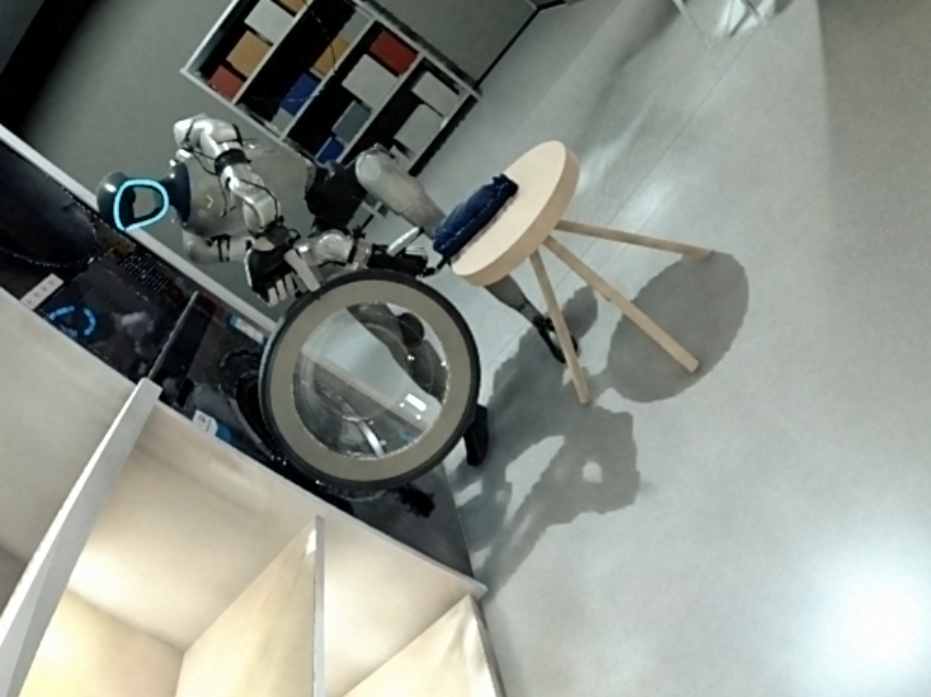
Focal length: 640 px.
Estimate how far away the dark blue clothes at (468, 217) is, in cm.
131.7
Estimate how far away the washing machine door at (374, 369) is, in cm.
128.6
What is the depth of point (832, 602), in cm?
63.8
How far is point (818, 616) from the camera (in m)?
0.64
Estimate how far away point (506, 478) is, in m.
1.50
